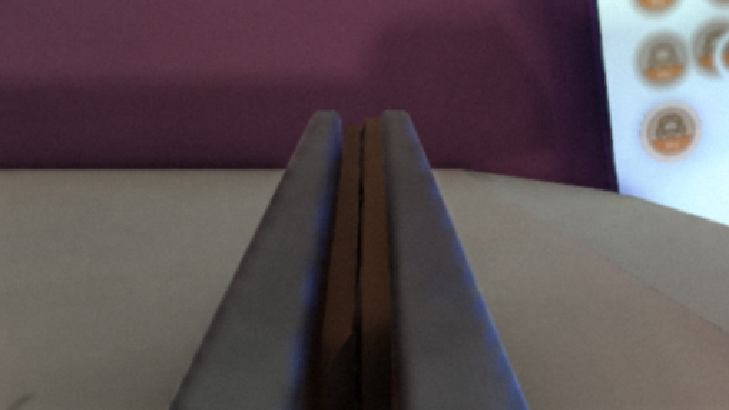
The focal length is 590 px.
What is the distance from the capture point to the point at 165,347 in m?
0.087

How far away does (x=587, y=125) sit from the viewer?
362 millimetres

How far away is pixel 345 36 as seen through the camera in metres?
0.355

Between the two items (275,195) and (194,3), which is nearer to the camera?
(275,195)

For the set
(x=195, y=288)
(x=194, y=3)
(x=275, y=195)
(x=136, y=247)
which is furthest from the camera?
(x=194, y=3)

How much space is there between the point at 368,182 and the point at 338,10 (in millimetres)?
315

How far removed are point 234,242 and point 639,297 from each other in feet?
0.323

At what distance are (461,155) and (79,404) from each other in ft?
1.028

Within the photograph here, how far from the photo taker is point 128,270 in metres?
0.130

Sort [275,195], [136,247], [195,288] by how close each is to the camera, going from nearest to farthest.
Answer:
[275,195]
[195,288]
[136,247]

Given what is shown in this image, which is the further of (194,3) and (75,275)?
(194,3)

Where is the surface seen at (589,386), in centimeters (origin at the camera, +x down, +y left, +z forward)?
(2.3, -2.9, 7.5)

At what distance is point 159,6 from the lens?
1.160 feet

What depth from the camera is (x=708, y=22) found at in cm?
31.7

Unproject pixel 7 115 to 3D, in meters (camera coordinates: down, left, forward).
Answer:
(-0.055, 0.219, 0.363)

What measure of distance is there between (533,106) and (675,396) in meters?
0.307

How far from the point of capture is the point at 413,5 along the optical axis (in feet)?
1.157

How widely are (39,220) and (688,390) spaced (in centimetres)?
18.8

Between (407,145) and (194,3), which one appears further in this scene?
(194,3)

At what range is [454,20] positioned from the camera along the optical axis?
35.4cm

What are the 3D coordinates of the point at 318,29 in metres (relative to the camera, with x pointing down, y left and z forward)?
(-0.105, 0.028, 0.355)

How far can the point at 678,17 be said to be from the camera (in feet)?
1.038

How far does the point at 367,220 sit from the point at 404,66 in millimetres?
318
